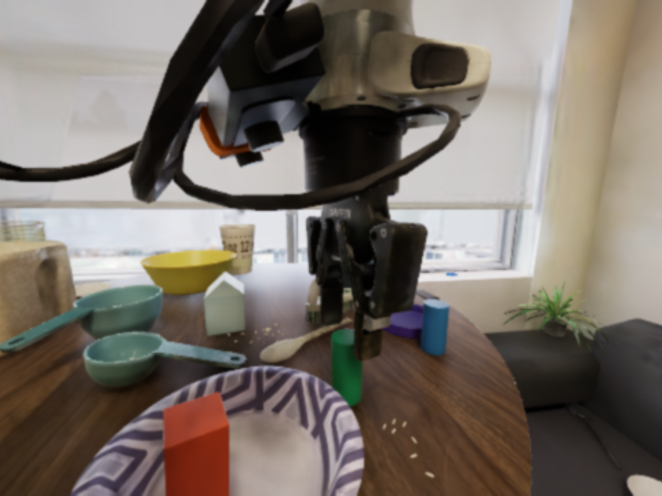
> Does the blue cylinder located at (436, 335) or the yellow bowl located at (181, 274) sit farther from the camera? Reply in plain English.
the yellow bowl
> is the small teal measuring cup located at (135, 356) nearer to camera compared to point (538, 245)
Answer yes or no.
yes
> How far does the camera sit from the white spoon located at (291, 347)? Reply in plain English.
About 31.2 centimetres.
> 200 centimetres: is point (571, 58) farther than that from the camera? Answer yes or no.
no
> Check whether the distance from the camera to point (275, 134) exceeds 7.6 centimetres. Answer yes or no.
yes
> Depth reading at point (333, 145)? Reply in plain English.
It's roughly 17.0 centimetres from the lens.
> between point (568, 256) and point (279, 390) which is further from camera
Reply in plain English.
Point (568, 256) is further.
